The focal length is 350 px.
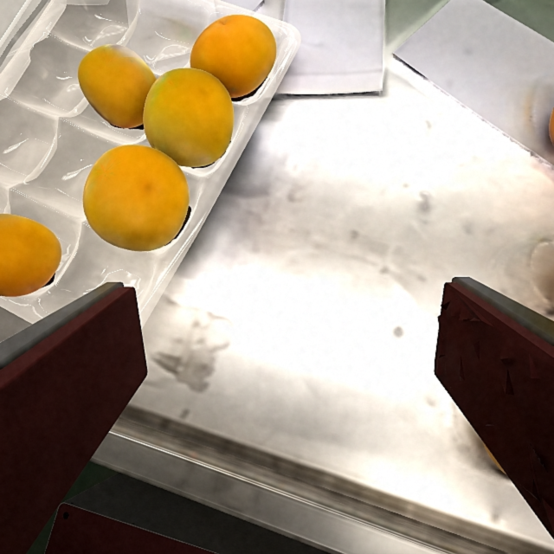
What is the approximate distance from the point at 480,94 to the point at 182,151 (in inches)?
6.68

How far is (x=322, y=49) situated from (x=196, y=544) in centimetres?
77.2

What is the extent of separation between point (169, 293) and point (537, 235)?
7.73 inches

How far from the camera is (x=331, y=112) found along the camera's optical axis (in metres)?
0.211

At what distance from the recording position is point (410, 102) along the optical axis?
0.205 meters

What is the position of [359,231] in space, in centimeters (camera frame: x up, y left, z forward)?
(2.5, -4.5, 19.1)

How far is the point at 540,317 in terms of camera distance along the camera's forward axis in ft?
0.170

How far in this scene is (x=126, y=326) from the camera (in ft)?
0.228

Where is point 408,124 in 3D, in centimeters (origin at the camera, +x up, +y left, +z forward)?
(8.8, -7.6, 20.2)

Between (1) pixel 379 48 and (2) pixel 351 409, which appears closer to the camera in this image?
(2) pixel 351 409

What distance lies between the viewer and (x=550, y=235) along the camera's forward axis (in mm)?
177

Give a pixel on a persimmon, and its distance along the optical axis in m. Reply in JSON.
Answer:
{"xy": [149, 191], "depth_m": 0.164}

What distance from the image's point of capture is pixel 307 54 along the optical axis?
220 millimetres

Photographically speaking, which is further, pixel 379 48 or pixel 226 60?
pixel 379 48

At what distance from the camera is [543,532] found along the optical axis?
14.9cm

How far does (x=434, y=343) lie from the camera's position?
173mm

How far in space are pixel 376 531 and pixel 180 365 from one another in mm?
117
